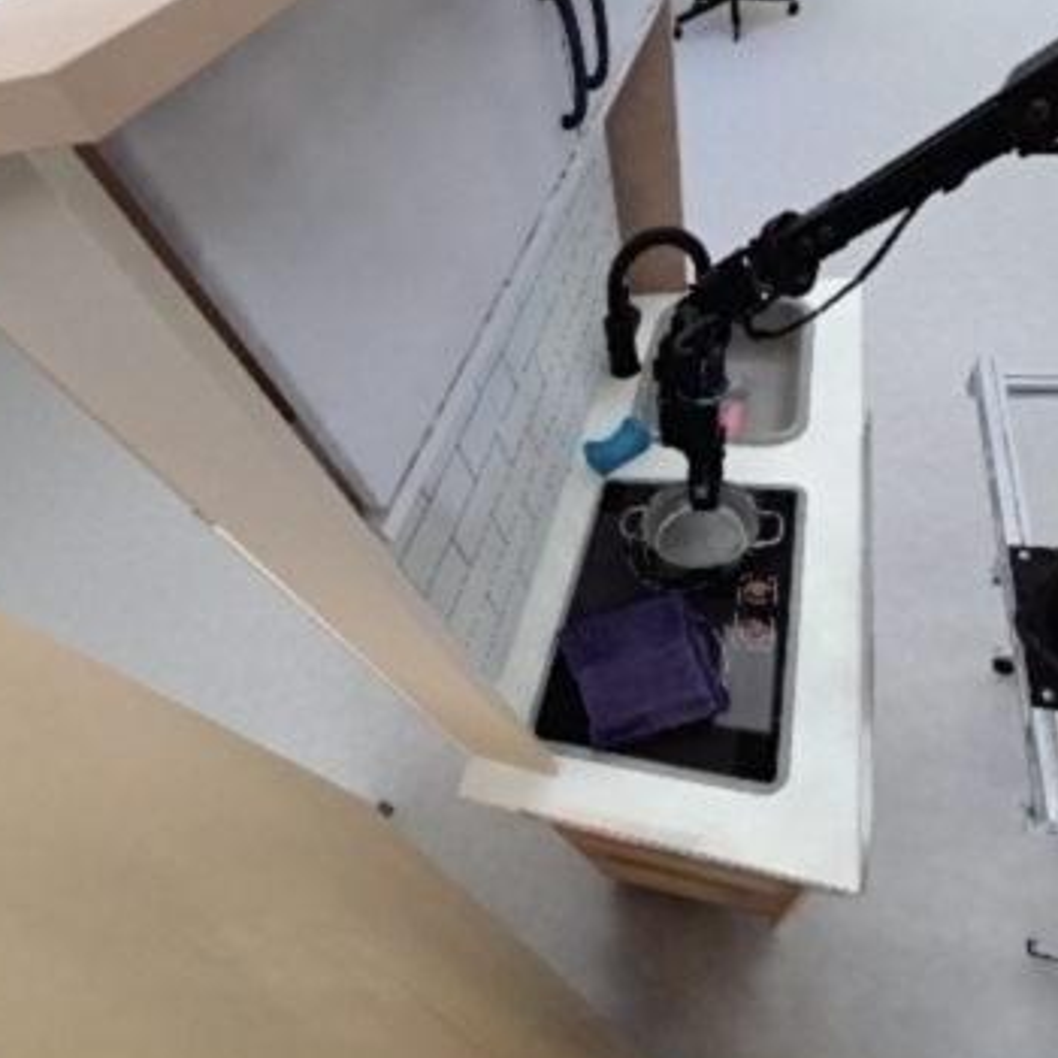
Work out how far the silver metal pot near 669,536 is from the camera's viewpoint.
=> Somewhere near 54.9 centimetres.
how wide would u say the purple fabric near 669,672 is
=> roughly 10.3 centimetres
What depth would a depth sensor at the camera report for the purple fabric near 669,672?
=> 46.3 centimetres from the camera.
